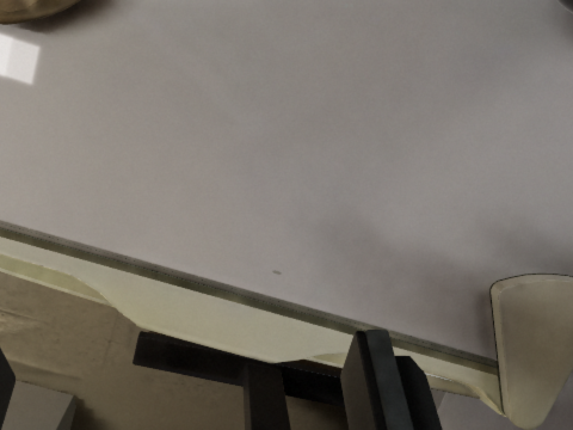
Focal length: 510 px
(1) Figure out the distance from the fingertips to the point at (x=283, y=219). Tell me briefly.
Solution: I'd put it at 0.213 m.
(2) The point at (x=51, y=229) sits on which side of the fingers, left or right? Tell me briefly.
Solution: Pretty sure it's left.
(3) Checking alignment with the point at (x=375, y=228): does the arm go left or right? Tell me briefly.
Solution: Confirmed: right.
